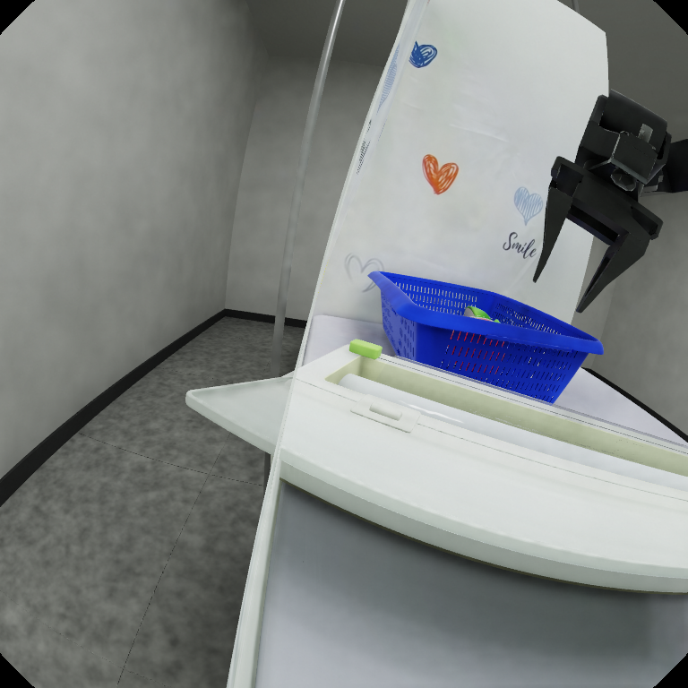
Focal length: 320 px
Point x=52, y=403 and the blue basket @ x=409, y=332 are 138.7 centimetres apart.
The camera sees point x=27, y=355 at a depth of 74.0 centimetres.
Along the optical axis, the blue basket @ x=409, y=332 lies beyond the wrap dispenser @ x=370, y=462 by 23.7 centimetres.
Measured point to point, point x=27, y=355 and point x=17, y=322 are 13.0 centimetres apart.
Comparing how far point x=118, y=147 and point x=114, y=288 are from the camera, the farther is point x=114, y=288.
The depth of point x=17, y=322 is 67.7 centimetres.
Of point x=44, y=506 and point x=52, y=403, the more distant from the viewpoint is point x=52, y=403.
